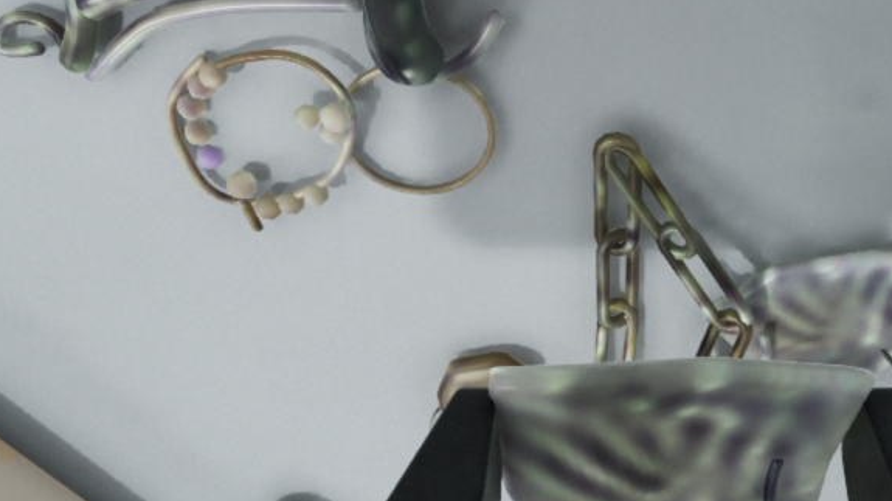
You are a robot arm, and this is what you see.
is the beaded hoop at (345, 115) thinner than 5 cm across
(Y/N) Y.
